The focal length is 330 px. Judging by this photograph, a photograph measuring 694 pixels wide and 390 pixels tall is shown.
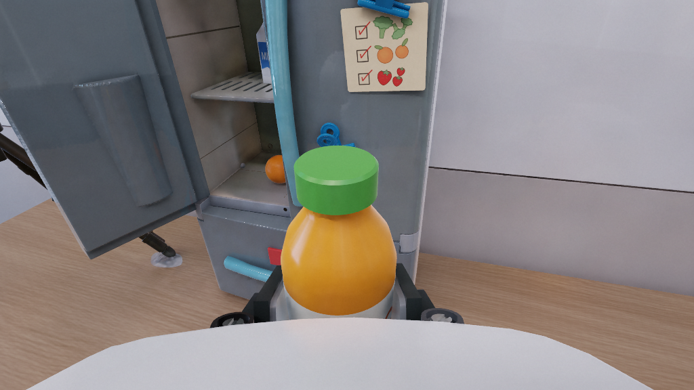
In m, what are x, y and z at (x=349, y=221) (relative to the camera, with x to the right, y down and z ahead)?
(0.001, 0.008, 0.101)

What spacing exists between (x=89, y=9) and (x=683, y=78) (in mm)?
781

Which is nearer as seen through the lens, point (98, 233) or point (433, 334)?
point (433, 334)

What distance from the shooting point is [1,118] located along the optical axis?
944 mm

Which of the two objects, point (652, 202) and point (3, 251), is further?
point (3, 251)

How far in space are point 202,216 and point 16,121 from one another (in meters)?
0.256

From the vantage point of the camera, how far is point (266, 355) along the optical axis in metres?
0.053

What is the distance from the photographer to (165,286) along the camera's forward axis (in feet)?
2.234

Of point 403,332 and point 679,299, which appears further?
point 679,299

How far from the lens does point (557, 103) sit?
0.544m

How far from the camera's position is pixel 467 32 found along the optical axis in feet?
1.732

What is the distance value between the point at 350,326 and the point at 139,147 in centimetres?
46.4

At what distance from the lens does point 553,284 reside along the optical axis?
25.92 inches

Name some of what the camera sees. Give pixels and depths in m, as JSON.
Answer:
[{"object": "cream shopping list paper", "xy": [394, 62], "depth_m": 0.342}, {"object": "toy juice bottle", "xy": [341, 262], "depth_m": 0.100}, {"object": "blue clip without paper", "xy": [335, 141], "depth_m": 0.380}]

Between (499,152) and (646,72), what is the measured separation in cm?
22.7

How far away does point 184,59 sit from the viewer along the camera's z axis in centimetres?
47.4

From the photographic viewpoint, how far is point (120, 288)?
67.8cm

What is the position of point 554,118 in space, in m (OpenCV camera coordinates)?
(0.349, -0.129, 0.556)
